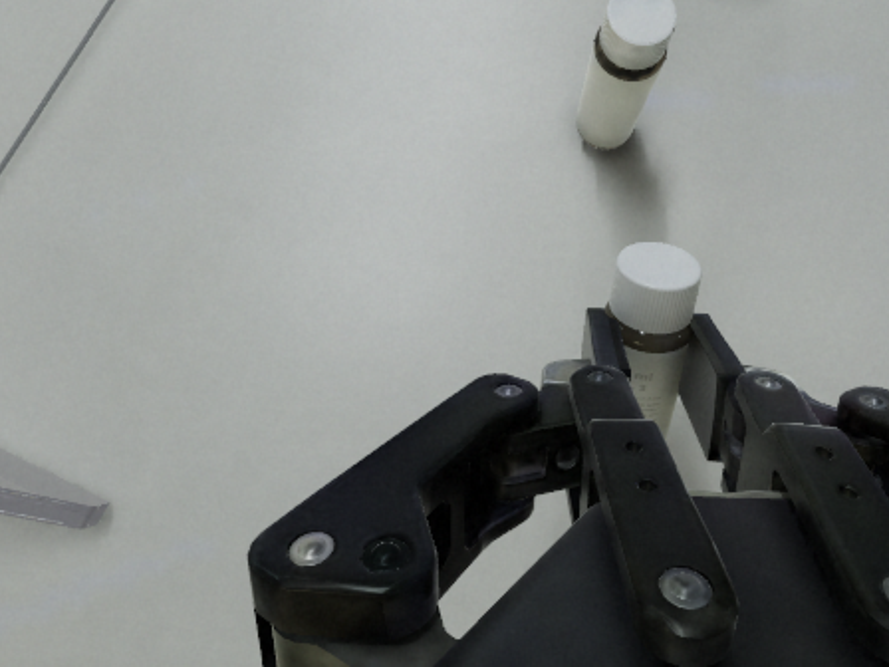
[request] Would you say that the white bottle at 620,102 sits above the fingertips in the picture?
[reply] yes
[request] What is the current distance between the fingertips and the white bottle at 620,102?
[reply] 89 mm
